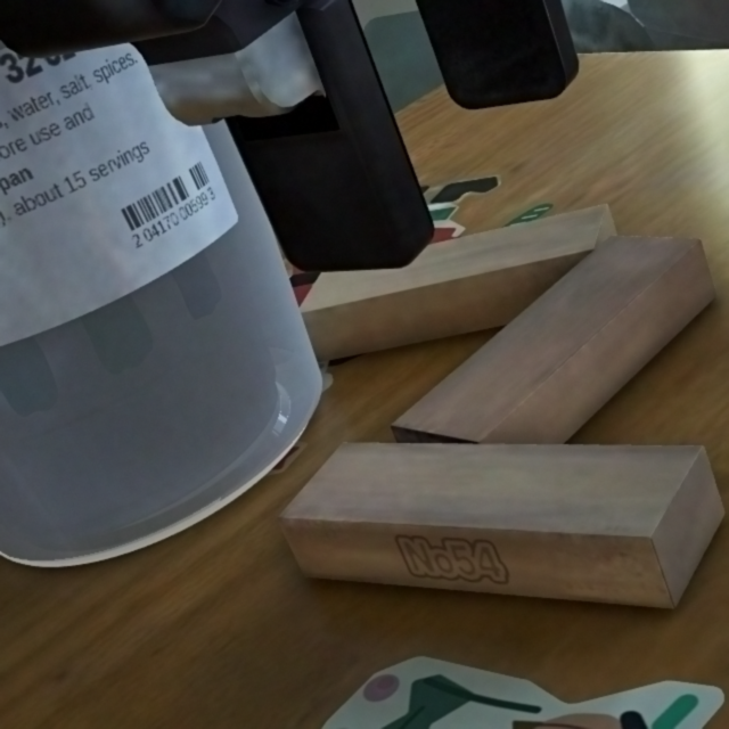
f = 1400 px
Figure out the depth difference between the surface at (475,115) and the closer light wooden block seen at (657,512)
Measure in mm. 256 mm.
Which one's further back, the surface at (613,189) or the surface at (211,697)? The surface at (613,189).
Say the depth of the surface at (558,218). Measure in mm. 332 mm.
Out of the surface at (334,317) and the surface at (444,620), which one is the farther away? The surface at (334,317).
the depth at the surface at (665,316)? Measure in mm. 289 mm.
